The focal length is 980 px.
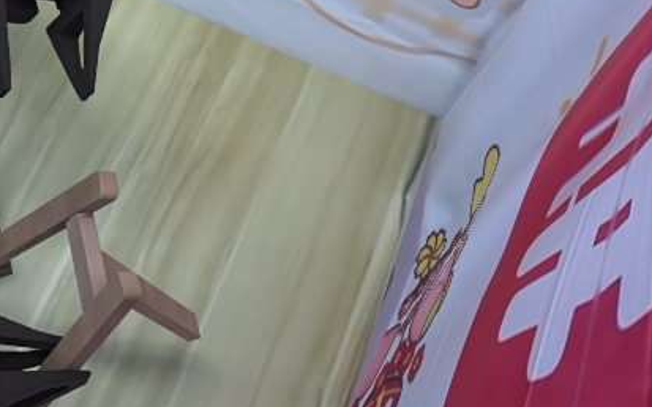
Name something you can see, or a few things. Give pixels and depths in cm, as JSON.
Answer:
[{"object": "light wooden easel stand", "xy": [103, 278], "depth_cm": 59.7}]

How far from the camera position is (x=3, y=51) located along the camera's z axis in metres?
0.631

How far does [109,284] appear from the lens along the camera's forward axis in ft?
1.881

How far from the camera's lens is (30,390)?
22.89 inches

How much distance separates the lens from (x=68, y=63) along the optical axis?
27.44 inches

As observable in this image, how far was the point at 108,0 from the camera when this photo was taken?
0.686m
